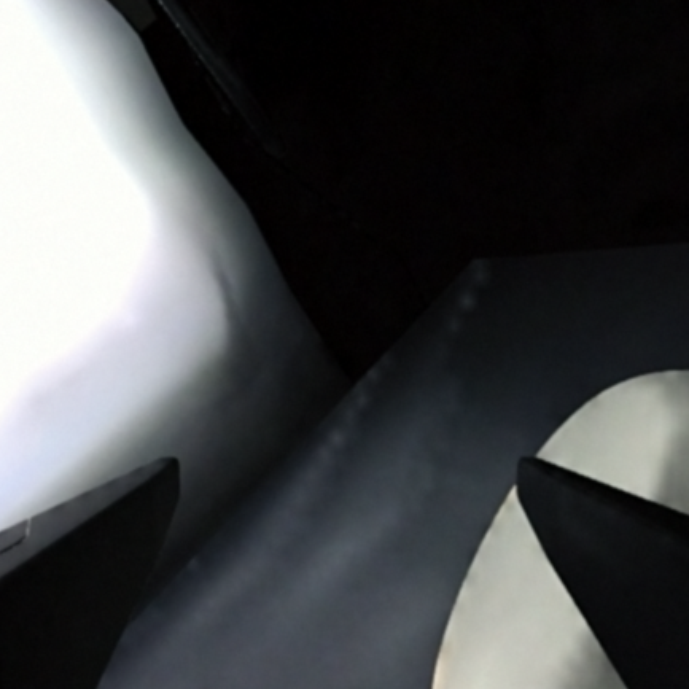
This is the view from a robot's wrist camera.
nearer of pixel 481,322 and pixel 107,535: pixel 107,535
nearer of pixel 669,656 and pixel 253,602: pixel 669,656
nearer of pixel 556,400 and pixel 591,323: pixel 556,400
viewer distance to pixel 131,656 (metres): 0.346
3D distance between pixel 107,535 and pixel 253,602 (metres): 0.312
